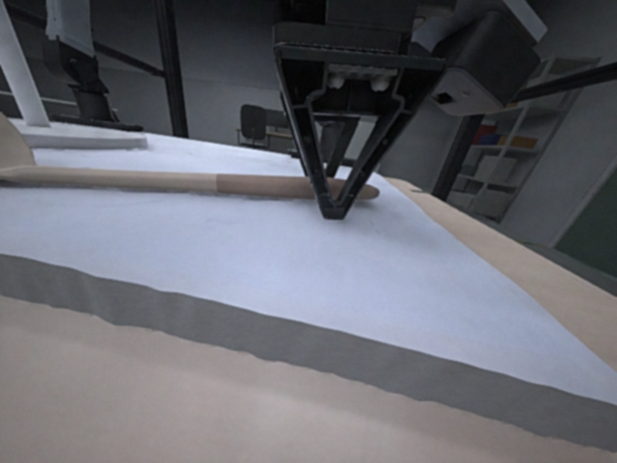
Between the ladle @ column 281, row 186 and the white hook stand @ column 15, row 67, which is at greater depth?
white hook stand
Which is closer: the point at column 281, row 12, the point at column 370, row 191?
point at column 281, row 12
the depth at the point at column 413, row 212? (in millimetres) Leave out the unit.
163
